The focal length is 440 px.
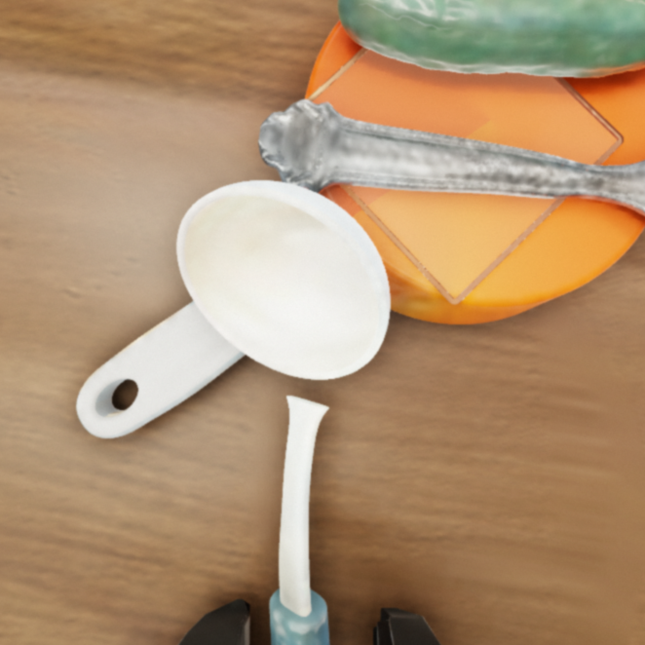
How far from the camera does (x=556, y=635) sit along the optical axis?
126 mm

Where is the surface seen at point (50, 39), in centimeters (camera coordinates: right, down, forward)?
(-8.2, -8.5, 12.5)

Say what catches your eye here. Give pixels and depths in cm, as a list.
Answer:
- grey fork (337, 150): 9.0 cm
- white ladle (309, 306): 11.0 cm
- green cucumber (414, 6): 7.8 cm

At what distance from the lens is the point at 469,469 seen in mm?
126

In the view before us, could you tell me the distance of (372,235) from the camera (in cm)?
9.5

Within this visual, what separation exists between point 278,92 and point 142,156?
0.144ft

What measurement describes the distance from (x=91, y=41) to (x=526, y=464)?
0.175 meters

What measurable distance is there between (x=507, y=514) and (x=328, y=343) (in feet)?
0.231

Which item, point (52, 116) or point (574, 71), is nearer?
point (574, 71)

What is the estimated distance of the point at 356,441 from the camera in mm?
126

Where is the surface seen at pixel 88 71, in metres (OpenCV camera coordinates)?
(-0.070, -0.075, 0.125)

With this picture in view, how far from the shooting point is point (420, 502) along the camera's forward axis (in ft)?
0.414

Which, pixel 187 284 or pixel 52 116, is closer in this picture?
pixel 187 284

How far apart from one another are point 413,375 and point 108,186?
4.05 inches

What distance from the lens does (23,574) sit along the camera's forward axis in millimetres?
127

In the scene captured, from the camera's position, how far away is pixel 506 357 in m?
0.125

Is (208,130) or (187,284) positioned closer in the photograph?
(187,284)

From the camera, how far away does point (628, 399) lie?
0.125 m
